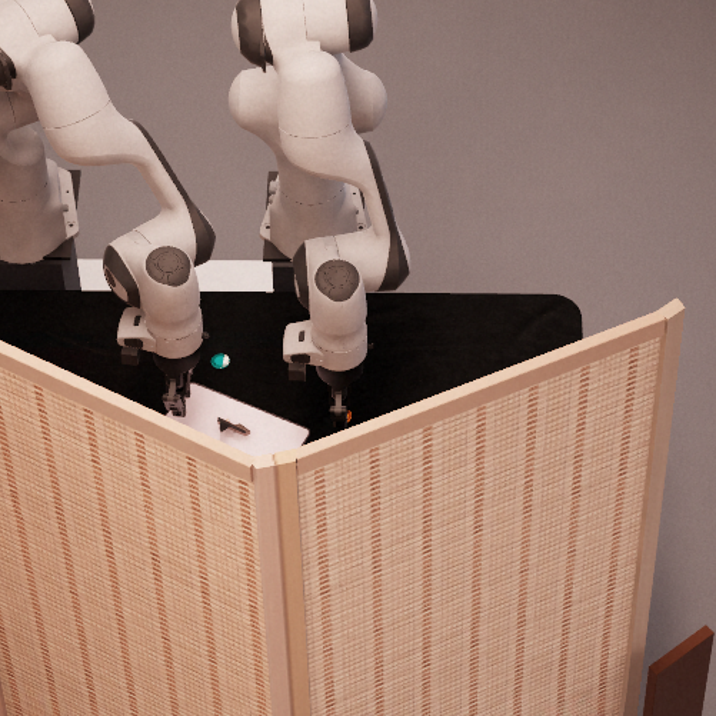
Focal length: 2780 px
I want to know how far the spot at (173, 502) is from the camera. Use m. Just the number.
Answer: 3.38
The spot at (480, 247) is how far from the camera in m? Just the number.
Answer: 5.72
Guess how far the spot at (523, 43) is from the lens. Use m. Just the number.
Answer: 6.09
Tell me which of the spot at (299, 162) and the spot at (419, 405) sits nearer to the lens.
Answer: spot at (419, 405)
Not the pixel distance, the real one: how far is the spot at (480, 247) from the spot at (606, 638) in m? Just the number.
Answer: 1.95
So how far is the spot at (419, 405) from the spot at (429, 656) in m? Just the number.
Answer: 0.55
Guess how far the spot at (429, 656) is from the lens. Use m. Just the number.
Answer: 3.70
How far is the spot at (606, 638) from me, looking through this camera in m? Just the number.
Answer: 3.87
